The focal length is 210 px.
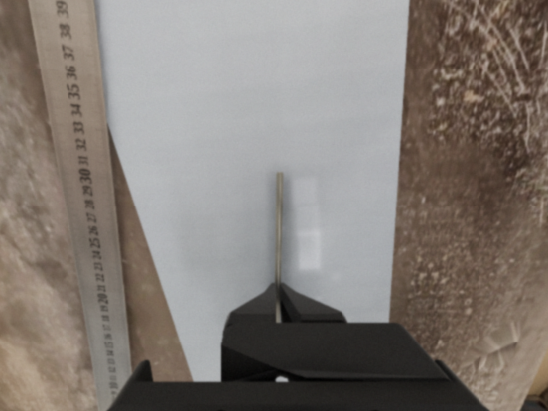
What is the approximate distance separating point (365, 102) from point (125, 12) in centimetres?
14.7

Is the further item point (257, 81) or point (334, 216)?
point (334, 216)

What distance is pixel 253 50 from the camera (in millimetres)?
125

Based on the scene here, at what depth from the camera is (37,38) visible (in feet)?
0.384

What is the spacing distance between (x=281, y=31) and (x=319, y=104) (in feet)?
0.146

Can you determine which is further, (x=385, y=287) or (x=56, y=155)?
(x=385, y=287)

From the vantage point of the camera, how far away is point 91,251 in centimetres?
15.0

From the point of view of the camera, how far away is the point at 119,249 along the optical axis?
15.0 cm

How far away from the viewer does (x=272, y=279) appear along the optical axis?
163 millimetres

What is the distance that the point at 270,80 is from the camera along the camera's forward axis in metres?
0.129

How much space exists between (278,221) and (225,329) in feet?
0.246

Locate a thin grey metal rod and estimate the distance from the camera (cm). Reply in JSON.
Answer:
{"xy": [278, 216], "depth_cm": 13.7}

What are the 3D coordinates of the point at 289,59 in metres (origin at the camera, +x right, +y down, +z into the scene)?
(0.009, -0.085, 0.126)

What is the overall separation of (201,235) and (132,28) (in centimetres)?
12.9

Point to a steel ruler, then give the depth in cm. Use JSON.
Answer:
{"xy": [75, 77], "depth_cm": 12.2}

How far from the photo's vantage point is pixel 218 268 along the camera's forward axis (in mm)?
159

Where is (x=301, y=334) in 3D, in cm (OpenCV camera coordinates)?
(1.0, 4.7, 7.3)

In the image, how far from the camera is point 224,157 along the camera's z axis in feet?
0.455

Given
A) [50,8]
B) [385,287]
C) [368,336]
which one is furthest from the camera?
[385,287]
